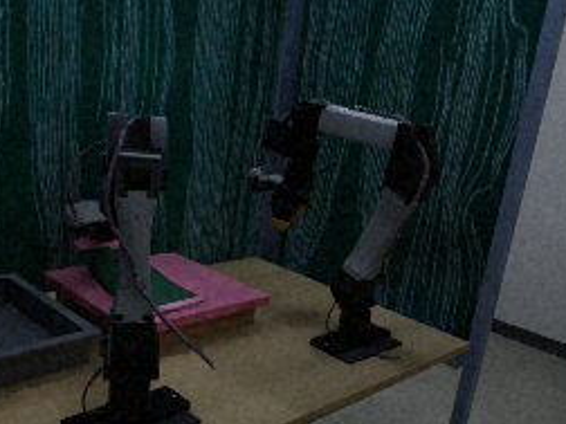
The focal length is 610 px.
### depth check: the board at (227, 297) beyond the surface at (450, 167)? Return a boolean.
false

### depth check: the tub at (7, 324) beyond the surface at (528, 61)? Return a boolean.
false

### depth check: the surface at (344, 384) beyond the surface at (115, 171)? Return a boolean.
true

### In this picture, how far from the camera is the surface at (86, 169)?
Roughly 1.34 meters.

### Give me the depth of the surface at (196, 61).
I'd say 1.51 meters.

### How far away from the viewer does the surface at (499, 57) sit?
Somewhere near 1.38 meters.

